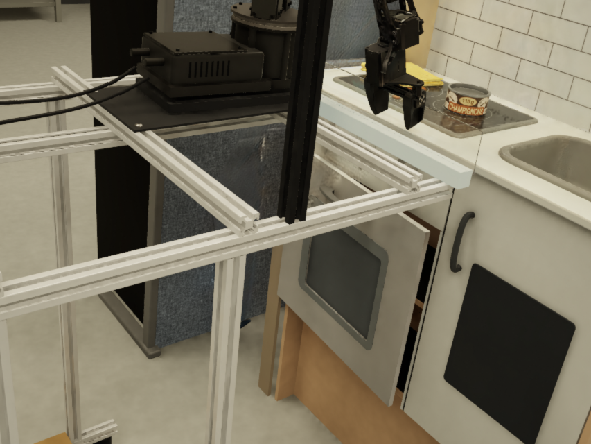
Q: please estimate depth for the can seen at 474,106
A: Approximately 40.8 in.
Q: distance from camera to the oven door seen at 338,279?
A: Its depth is about 45.5 in.
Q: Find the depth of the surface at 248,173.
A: Approximately 57.0 in.
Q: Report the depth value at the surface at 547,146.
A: Depth: 38.7 in.
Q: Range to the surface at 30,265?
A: Depth: 70.9 in.
